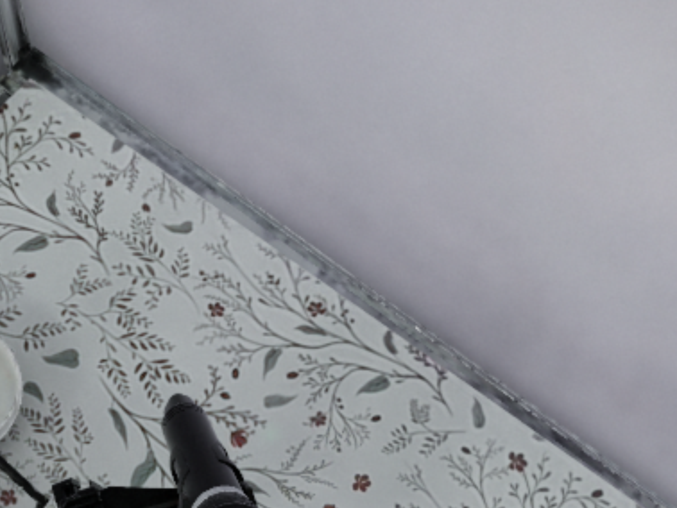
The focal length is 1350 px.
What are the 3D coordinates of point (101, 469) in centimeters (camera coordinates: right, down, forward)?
(-20.8, 19.0, 120.1)

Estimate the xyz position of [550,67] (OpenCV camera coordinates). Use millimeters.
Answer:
(137, -121, 868)

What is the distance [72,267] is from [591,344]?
19.41 inches

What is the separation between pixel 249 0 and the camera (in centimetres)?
105.5

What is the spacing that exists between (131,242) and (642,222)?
0.548 metres

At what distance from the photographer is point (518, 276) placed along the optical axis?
1.102 m

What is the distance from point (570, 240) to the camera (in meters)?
1.008

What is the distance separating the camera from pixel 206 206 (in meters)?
1.320

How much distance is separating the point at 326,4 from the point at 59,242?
0.430 meters

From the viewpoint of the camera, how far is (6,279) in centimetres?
127.1

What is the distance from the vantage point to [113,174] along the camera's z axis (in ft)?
4.354

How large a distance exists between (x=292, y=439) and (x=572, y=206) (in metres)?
0.388

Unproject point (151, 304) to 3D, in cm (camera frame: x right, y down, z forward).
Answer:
(-17.3, 4.8, 127.2)

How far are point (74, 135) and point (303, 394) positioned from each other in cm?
34.5

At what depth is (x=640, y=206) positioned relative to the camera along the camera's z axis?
3.008 feet

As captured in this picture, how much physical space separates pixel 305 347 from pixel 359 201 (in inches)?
6.41

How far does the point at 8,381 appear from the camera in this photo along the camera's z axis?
120.2 centimetres

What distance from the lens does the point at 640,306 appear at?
1013 millimetres
